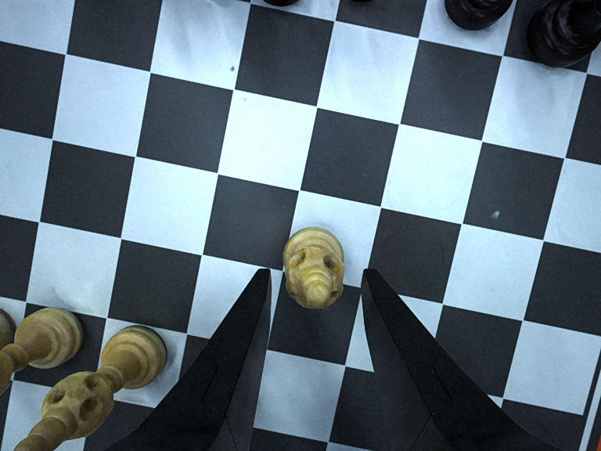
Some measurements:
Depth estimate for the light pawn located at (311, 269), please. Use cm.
It's 10.3 cm away.
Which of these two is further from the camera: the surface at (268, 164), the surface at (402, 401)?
I'd go with the surface at (268, 164).
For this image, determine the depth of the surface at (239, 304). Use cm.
It's 9.3 cm away.
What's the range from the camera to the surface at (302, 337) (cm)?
Estimated at 16.0 cm.
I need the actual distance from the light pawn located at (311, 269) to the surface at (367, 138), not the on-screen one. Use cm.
Approximately 8.0 cm.
